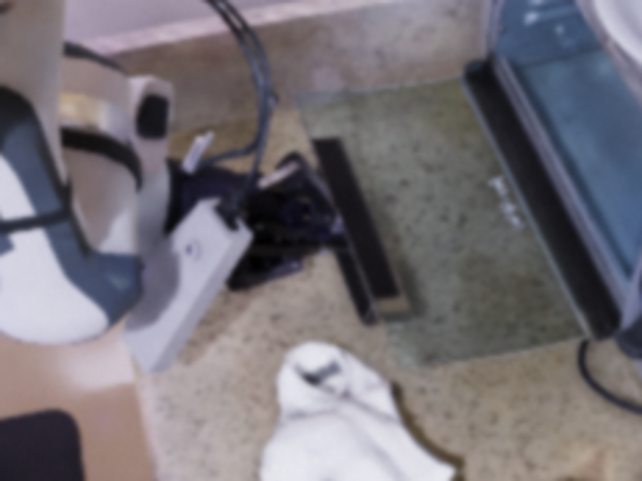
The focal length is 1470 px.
depth to the spot at pixel <51, 207>: 77.1 cm
the spot at pixel <26, 126> depth estimate: 71.7 cm
closest between the spot at pixel <12, 37> and the spot at pixel <548, 20>: the spot at pixel <12, 37>
nearer the camera, the spot at pixel <610, 449> or the spot at pixel <120, 257>: the spot at pixel <120, 257>
distance from camera to the spot at pixel <129, 223>: 88.5 cm
straight-line distance the spot at pixel <129, 223> to the spot at pixel <12, 37>: 21.1 cm
